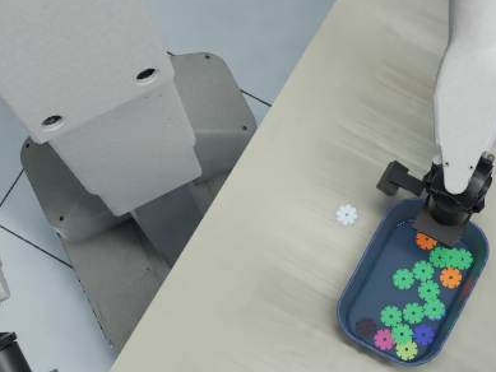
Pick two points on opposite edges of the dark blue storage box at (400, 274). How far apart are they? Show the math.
True size ≈ 17.0 cm
Endpoints: (362, 255), (464, 308)
Size in pixels = √((464 − 362)² + (308 − 255)²) = 115 px
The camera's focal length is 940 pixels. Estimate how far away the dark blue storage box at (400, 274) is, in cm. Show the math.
Distance = focal length × true size ÷ size in pixels = 940 × 17.0 ÷ 115 = 139.0 cm
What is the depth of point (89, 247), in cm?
204.5
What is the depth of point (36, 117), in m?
1.043
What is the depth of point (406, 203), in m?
1.430
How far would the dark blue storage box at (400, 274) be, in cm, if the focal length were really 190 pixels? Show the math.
Distance = focal length × true size ÷ size in pixels = 190 × 17.0 ÷ 115 = 28.1 cm
